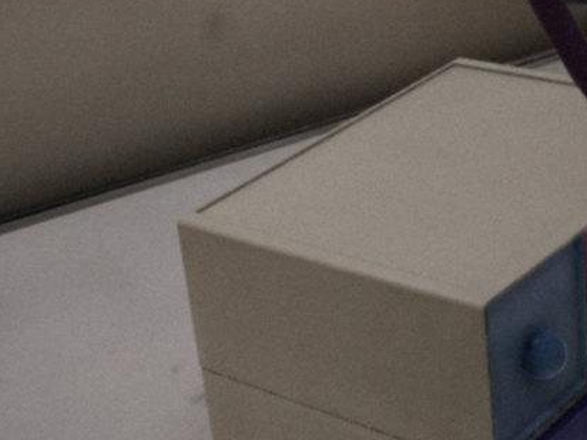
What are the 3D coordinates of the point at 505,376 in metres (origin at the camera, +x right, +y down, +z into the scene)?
(0.087, 0.065, 0.648)

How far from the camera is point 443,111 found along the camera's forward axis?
808 mm

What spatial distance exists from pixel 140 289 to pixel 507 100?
1.023 ft

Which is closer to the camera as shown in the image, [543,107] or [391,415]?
[391,415]

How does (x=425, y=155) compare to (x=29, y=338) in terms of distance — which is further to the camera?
(x=29, y=338)

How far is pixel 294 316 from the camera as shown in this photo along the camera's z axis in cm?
69.4

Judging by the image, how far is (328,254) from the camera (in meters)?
0.672

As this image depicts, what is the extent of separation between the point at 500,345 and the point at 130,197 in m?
0.551

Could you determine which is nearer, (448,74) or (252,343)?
(252,343)

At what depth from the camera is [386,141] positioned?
781mm

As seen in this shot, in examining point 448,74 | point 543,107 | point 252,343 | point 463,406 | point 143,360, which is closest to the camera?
point 463,406

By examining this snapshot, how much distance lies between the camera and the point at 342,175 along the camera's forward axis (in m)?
0.749

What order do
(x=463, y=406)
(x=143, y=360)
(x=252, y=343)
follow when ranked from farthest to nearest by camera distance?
(x=143, y=360), (x=252, y=343), (x=463, y=406)

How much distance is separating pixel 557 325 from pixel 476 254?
1.94 inches

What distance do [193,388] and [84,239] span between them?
22.6 cm

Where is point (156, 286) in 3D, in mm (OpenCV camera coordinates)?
(-89, 43, 1017)

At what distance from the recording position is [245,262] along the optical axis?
701 mm

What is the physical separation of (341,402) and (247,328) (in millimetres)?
57

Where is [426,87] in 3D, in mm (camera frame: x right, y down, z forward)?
(71, -71, 841)

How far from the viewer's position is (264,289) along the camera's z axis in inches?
27.57

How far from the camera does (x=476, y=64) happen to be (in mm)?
858

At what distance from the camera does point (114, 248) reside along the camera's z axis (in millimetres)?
1075

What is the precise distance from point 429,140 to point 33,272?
1.234 feet
